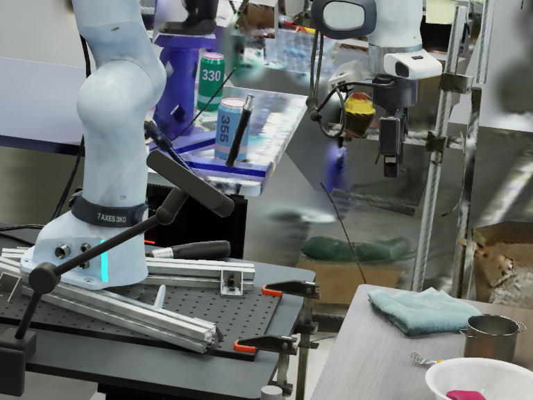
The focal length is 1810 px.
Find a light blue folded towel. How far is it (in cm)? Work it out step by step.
Position in the image: (413, 310)
Edges: (378, 311), (479, 311)
Span in pixels = 479 − 378 = 101 px
Actual span ≈ 19.2 cm
Distance from the camera = focal length × actual span / span in pixels = 1810 × 19.2 / 101 = 344.1 cm
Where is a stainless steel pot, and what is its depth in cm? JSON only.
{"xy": [482, 332], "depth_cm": 320.1}
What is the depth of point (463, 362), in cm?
306.5
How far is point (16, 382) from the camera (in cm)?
294.7
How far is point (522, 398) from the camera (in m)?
3.037
